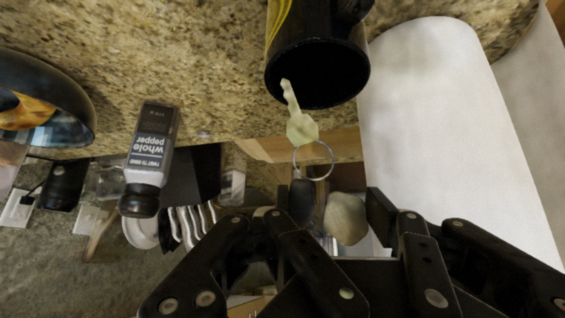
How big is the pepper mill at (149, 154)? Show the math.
True size ≈ 12.8 cm
Edges: (143, 183), (160, 103)
Apparent size = sqrt((160 - 143)^2 + (183 - 103)^2) = 82 px
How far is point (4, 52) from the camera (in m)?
0.279
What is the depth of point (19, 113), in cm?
36.4
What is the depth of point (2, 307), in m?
0.720
